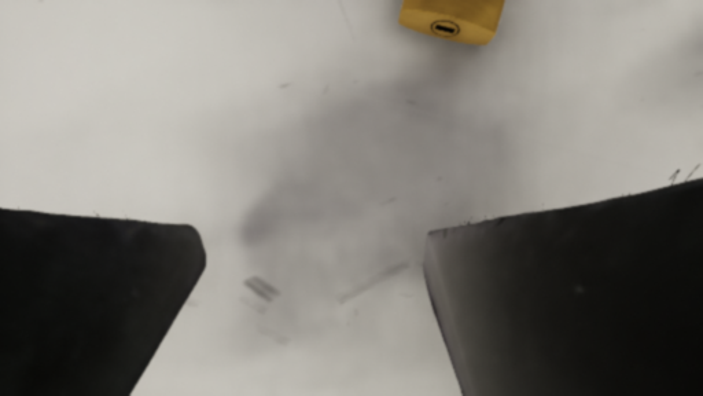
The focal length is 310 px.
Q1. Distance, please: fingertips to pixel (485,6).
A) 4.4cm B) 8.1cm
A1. B

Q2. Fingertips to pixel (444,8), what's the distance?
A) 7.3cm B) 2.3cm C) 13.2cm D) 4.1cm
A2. A

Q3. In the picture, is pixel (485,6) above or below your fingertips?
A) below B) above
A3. B

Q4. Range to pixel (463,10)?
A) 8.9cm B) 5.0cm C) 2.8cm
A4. A

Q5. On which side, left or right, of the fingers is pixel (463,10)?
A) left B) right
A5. B

